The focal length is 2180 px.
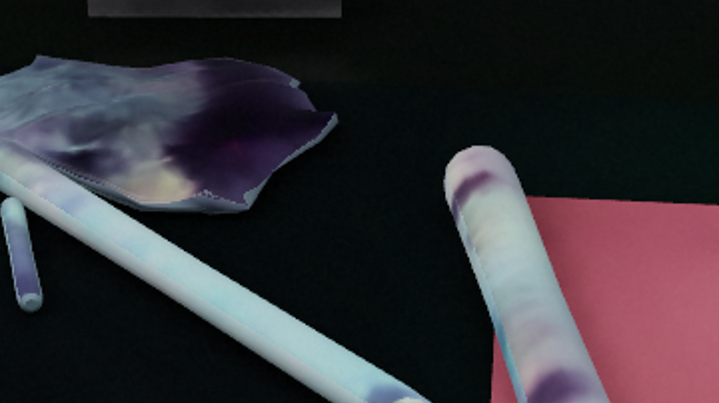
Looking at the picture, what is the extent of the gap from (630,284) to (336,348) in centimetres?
14.2

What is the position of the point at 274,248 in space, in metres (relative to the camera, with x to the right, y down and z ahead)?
(-0.035, 0.020, 0.911)

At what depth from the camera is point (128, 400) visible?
32.02 inches

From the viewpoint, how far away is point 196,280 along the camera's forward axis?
85.4 centimetres

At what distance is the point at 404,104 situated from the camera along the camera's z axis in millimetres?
1029

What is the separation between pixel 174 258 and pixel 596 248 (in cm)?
17.8

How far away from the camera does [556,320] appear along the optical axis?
804mm

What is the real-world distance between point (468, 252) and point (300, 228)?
86 mm

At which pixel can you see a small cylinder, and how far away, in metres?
[24, 256], 0.884 metres

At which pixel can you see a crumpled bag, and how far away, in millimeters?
[204, 136], 961 millimeters

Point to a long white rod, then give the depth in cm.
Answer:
(124, 238), 88.2 cm

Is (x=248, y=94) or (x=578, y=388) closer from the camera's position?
(x=578, y=388)

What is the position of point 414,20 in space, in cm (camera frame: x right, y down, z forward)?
(2.8, -9.2, 111.2)

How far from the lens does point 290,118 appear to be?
986 millimetres

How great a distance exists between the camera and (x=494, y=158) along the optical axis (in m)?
0.91

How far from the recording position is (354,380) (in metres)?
0.79

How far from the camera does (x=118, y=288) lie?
882 millimetres

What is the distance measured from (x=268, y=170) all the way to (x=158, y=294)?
10.2 cm

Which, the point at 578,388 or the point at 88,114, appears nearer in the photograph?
the point at 578,388
